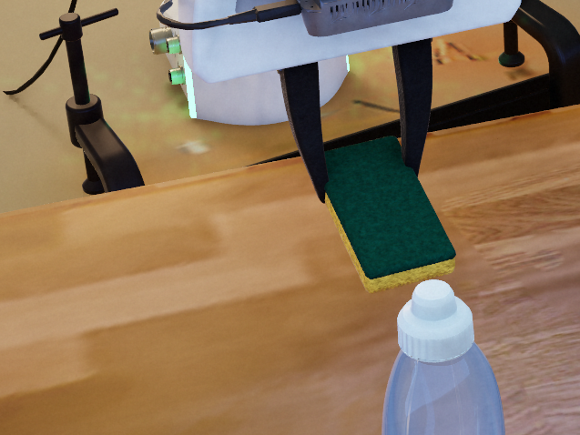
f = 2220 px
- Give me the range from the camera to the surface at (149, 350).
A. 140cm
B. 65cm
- A.
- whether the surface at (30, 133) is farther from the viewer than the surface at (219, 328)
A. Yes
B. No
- A.
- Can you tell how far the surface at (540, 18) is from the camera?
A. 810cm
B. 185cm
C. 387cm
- B.
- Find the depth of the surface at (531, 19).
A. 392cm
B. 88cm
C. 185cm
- C.
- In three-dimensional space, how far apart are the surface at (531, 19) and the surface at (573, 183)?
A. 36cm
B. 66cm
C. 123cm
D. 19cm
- A.
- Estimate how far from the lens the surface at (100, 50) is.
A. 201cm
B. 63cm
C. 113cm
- A.
